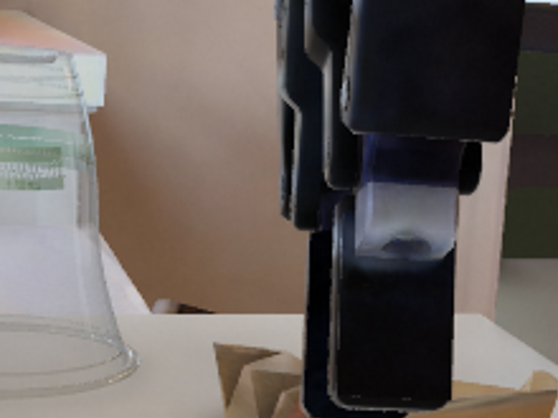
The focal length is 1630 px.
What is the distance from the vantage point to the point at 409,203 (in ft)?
0.912

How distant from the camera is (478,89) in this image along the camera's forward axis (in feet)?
0.876

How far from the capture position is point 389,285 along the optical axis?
0.288m

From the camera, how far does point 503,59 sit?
26.6cm

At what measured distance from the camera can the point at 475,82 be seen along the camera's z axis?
267 millimetres

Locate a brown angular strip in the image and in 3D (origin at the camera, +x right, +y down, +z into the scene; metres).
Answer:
(270,401), at (-0.003, 0.059, 0.499)

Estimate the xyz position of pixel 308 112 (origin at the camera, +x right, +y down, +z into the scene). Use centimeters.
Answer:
(0.6, -1.9, 33.0)

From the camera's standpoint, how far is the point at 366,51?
10.38 inches

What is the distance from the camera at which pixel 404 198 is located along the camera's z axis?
0.912ft

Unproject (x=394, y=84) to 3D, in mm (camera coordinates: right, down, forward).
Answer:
(19, -20, 265)

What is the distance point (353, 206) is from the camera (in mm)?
289
